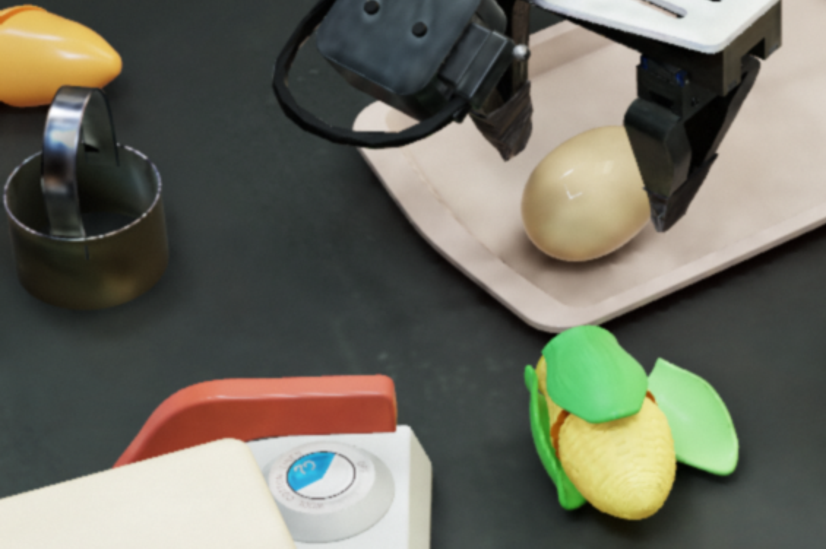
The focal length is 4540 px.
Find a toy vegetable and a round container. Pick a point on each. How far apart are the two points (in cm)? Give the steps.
Toy vegetable: pixel (598, 462), depth ≈ 150.7 cm
Round container: pixel (56, 174), depth ≈ 158.9 cm
Difference across the image ≈ 21.5 cm
Depth difference = 158.9 - 150.7 = 8.2 cm
Total distance = √(difference across the image² + depth difference²) = √(21.5² + 8.2²) = 23.0 cm
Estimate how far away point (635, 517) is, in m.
1.51
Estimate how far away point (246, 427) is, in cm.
148.1
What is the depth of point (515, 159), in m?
1.68
